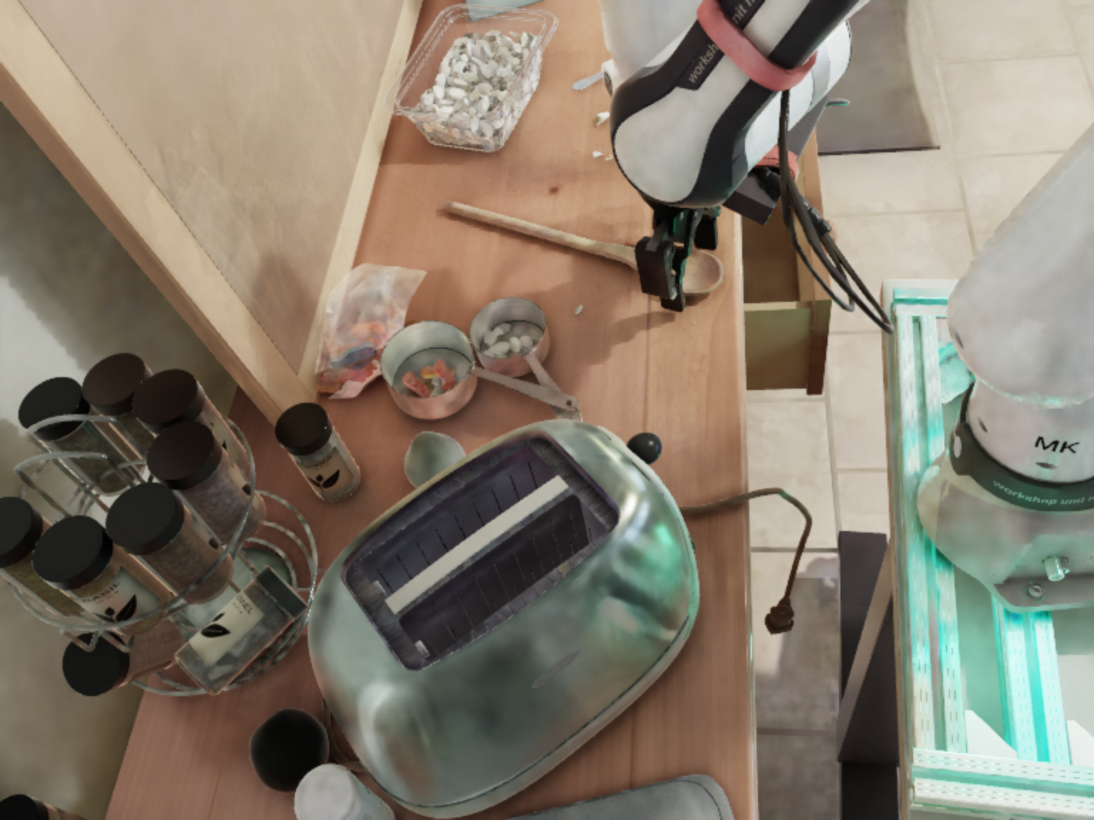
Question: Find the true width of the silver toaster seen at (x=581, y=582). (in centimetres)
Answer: 24.7

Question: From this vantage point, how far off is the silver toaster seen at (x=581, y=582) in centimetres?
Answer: 59.8

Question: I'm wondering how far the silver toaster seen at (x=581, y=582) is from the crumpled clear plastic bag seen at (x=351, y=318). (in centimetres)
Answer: 45.0

